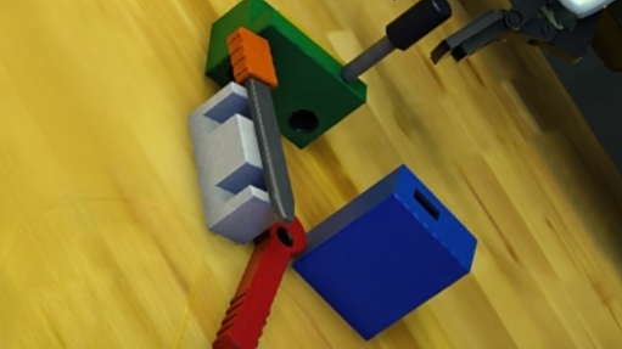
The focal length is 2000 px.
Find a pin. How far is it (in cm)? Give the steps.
Pixel: (409, 31)
Edges: (342, 78), (446, 0)
Size in the image = √((446 − 342)² + (78 − 0)²) = 130 px
Physical size ≈ 7.8 cm
Depth = focal length × physical size ÷ size in the image = 2000 × 7.8 ÷ 130 = 120.0 cm
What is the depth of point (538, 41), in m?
1.148
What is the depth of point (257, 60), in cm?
109.4
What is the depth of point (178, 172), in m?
1.055
